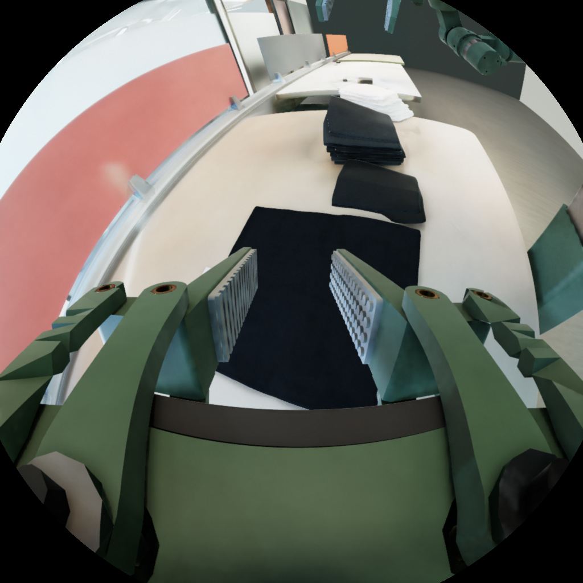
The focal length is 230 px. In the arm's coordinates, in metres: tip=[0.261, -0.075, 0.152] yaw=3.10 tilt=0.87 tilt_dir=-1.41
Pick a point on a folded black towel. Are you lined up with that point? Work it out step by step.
Folded black towel: at (398, 203)
Going straight down, the gripper lands at: (323, 347)
Gap right in the picture ~ 0.154 m
Gap up in the picture ~ 0.243 m
Picture right, in the arm's axes = (cos(yaw), sin(yaw)) = (cos(3.10), sin(3.10)) = (-0.999, 0.042)
Picture up, in the arm's axes = (-sin(yaw), cos(yaw)) = (-0.042, -0.999)
Move = gap right * picture right + gap up * picture up = 0.154 * (-0.999, 0.042) + 0.243 * (-0.042, -0.999) = (-0.164, -0.236) m
Target = tip + move = (0.261, -0.075) + (-0.164, -0.236) = (0.097, -0.311) m
Distance to move = sqrt((-0.164)**2 + (-0.236)**2) = 0.287 m
Lined up (within 0.02 m)? 0.287 >= 0.02, so no
